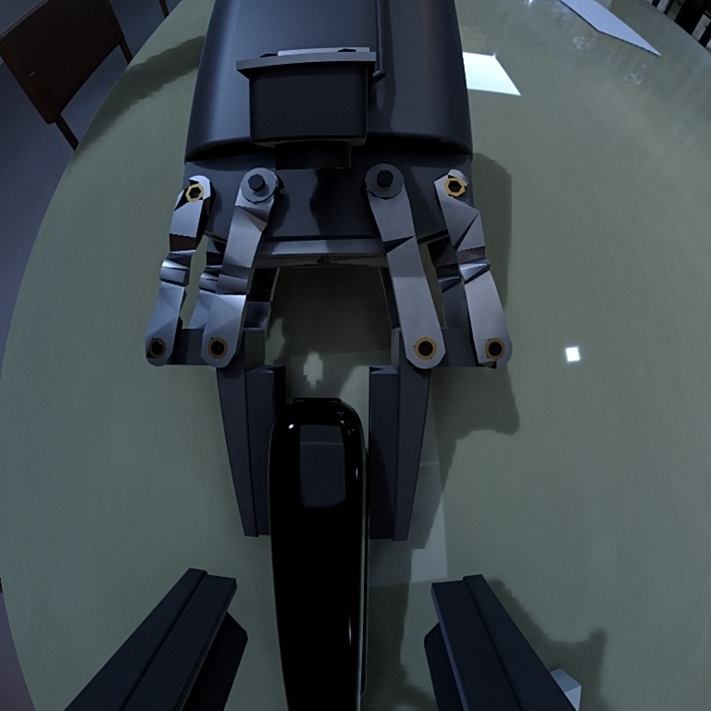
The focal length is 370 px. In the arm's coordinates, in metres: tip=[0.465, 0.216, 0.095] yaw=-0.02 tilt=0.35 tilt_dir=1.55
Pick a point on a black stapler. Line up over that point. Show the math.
Black stapler: pixel (328, 448)
Where the gripper would land: (335, 601)
Offset right in the picture ≈ -0.001 m
Offset up in the picture ≈ 0.041 m
Picture right, in the arm's axes = (cos(yaw), sin(yaw)) = (cos(-0.02), sin(-0.02)) = (1.000, -0.020)
Picture up, in the arm's axes = (-sin(yaw), cos(yaw)) = (0.020, 1.000)
Move = offset right × picture right + offset up × picture up = -0.001 × (1.000, -0.020) + 0.041 × (0.020, 1.000) = (0.000, 0.041) m
Target = tip + move = (0.465, 0.216) + (0.000, 0.041) = (0.465, 0.257) m
Length of the move = √(0.000² + 0.041²) = 0.041 m
Lined up before the move (within 0.02 m)? 0.041 ≥ 0.02, so no
